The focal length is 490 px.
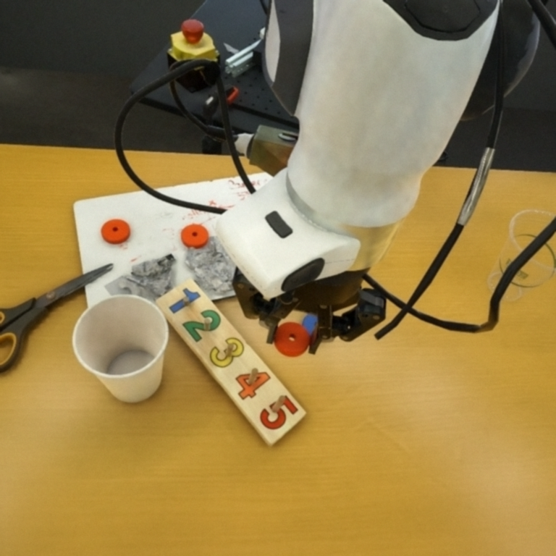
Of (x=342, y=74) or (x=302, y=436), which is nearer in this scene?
(x=342, y=74)

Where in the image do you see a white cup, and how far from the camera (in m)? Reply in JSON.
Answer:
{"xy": [116, 350], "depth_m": 0.552}

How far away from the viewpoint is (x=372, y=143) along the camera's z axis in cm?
25.0

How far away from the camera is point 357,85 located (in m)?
0.23

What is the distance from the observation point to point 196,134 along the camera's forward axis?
88.89 inches

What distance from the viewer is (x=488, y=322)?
0.25 metres

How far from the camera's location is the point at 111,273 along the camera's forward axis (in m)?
0.62

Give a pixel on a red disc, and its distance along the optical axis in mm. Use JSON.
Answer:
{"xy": [286, 330], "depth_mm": 507}

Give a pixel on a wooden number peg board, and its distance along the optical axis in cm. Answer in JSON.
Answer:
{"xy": [239, 370], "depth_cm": 55.7}

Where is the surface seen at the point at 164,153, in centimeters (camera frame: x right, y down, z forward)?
(-17.6, -19.3, 76.1)

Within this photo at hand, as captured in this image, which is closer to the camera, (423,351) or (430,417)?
(430,417)

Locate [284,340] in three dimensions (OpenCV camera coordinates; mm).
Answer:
(6, 64, 499)

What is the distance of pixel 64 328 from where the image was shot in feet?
1.91

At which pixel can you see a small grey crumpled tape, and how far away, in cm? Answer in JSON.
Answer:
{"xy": [154, 285], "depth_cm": 60.2}

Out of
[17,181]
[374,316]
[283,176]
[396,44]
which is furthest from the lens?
[17,181]

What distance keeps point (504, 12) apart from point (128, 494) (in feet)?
1.69

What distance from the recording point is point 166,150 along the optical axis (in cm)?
217.4

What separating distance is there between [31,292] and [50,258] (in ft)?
0.17

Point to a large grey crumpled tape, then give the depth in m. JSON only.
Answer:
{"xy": [211, 276], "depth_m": 0.625}

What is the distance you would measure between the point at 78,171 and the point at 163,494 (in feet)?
1.56

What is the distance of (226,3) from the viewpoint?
1.12m

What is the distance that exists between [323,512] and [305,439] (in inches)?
2.97
